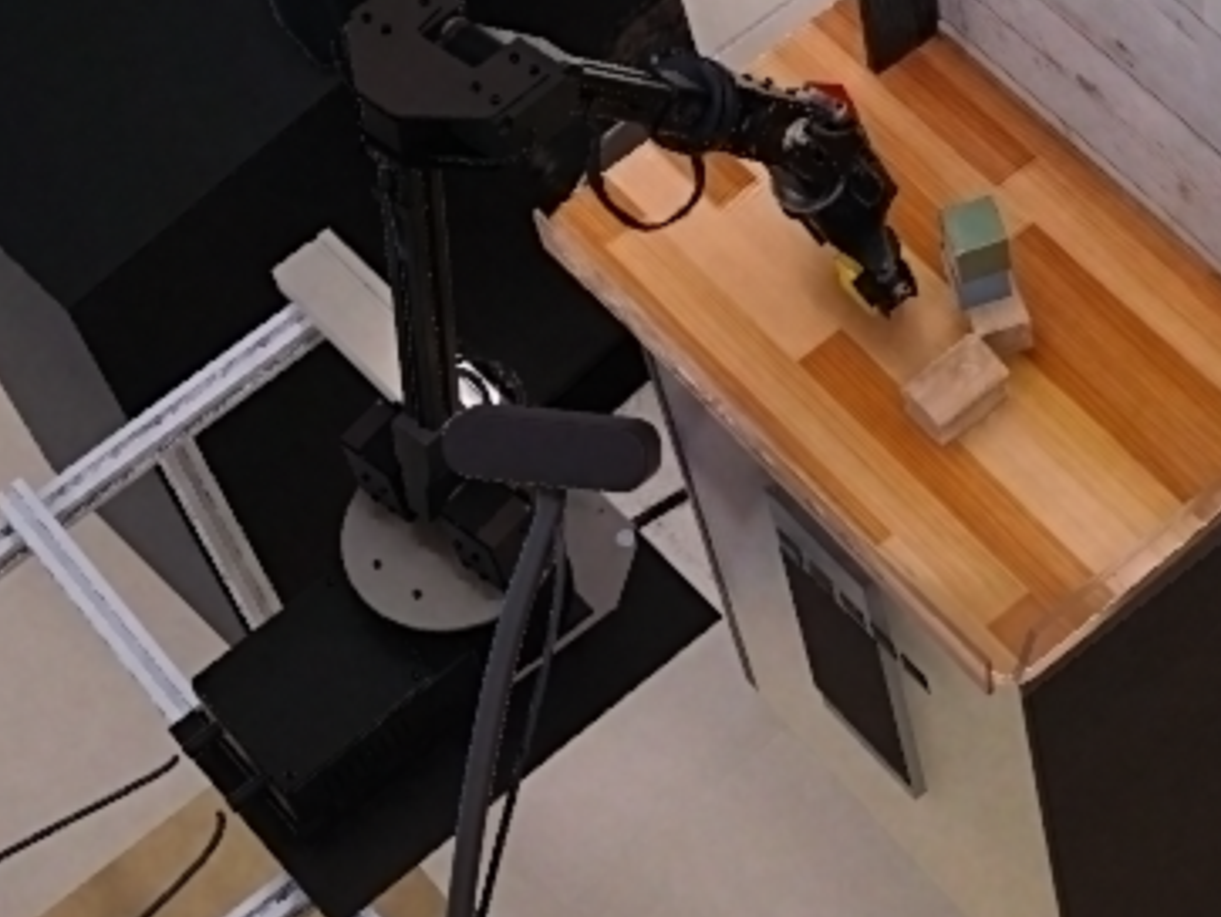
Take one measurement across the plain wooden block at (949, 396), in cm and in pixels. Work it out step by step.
True span ≈ 5.5 cm
Endpoints: (917, 424), (997, 358)
Apparent span = √((997 - 917)² + (424 - 358)²) = 104 px
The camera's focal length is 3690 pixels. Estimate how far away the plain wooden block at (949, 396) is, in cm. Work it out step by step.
Distance from the camera = focal length · true span / apparent span = 3690 · 5.5 / 104 = 195.1 cm
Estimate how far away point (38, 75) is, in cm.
223.2
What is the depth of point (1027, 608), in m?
1.89
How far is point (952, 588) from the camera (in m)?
1.91
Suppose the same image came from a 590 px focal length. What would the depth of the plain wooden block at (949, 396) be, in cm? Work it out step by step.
Distance from the camera = focal length · true span / apparent span = 590 · 5.5 / 104 = 31.2 cm
